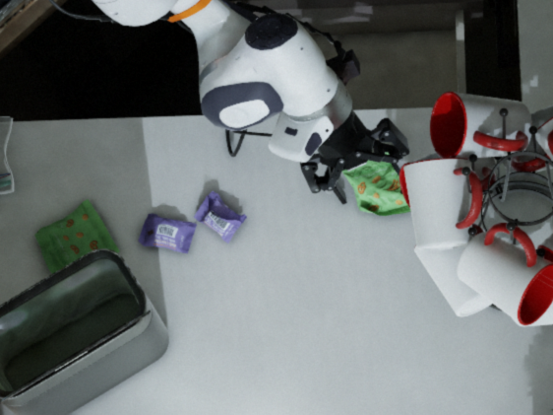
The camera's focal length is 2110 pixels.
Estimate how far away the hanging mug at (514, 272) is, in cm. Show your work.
True size ~ 13.2 cm
Endpoints: (471, 240), (552, 300)
Size in pixels = sqrt((552 - 471)**2 + (300 - 240)**2) = 101 px
Distance from the camera = focal length * true size / size in pixels = 2110 * 13.2 / 101 = 275.8 cm
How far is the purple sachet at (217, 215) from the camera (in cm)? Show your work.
True size ~ 6.5 cm
Endpoints: (201, 203), (237, 229)
Size in pixels = sqrt((237 - 201)**2 + (229 - 203)**2) = 44 px
Distance from the camera = focal length * true size / size in pixels = 2110 * 6.5 / 44 = 311.7 cm
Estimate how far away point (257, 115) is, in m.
2.826
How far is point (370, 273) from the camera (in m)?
3.012
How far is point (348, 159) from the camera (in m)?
2.958
